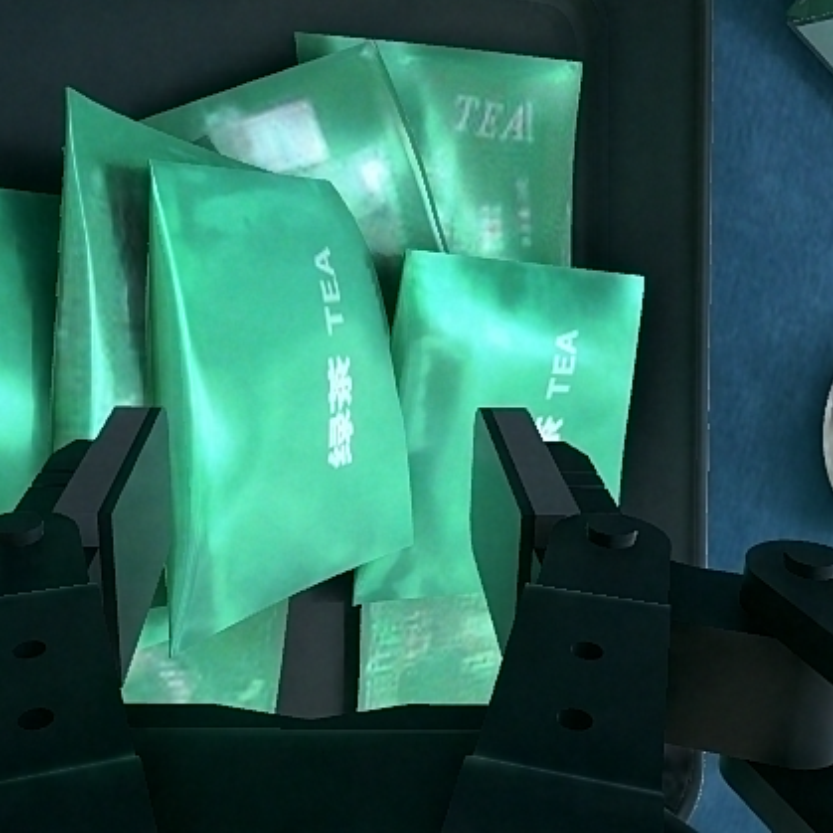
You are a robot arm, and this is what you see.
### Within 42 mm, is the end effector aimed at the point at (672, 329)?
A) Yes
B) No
B)

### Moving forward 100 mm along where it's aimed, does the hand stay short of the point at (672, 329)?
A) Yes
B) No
A)

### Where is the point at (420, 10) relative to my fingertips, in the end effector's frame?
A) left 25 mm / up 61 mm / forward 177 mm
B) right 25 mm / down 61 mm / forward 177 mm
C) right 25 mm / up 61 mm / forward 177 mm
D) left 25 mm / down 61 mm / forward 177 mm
C)

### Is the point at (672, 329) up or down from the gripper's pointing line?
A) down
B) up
A)

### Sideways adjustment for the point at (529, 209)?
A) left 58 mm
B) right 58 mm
B)

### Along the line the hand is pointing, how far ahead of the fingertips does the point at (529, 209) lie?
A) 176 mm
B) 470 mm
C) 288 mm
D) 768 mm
A)

